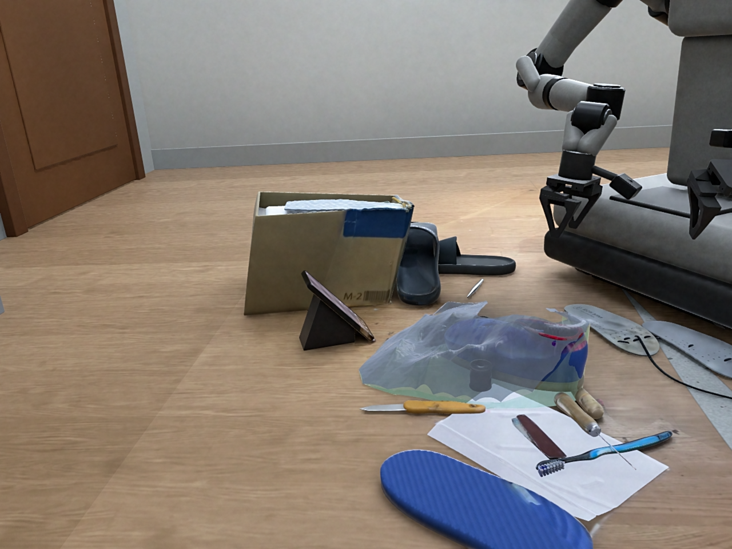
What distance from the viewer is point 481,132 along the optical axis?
9.431 feet

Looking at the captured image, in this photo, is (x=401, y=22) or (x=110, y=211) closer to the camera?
(x=110, y=211)

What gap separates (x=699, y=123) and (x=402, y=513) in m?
0.92

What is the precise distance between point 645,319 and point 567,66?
6.408ft

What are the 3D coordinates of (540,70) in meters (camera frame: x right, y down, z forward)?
(0.368, -0.432, 1.292)

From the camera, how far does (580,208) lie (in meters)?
1.25

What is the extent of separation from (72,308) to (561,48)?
1.19 m

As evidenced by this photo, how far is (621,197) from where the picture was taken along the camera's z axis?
1197 millimetres

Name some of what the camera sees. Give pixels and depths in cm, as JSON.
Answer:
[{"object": "blue black toothbrush", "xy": [591, 454], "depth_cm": 75.0}, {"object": "grey insole", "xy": [603, 321], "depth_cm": 110.5}, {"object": "dark sandal", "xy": [452, 257], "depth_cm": 139.3}, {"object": "translucent plastic bag", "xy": [509, 359], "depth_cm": 87.3}]

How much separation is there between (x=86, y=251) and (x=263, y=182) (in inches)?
37.62

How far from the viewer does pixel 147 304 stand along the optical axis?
1.34m

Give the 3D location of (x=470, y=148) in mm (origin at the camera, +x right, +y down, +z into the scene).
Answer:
(494, -597, 2894)

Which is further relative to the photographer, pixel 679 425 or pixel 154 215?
pixel 154 215

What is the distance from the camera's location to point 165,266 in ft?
5.21

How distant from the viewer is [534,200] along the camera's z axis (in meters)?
2.02

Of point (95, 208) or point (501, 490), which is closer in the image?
point (501, 490)

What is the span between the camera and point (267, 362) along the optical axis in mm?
1050

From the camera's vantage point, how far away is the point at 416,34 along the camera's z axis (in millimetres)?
2751
